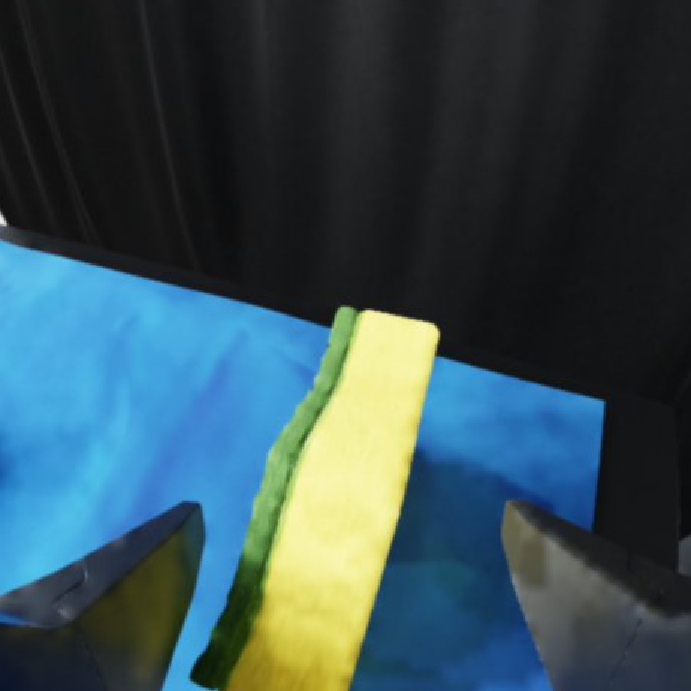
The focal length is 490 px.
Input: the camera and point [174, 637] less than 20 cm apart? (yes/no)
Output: yes
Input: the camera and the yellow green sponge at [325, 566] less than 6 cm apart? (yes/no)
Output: no
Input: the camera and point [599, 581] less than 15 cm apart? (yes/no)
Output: yes
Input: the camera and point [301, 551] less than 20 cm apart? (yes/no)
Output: yes
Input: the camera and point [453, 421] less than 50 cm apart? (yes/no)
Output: yes
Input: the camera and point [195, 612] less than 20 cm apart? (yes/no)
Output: yes
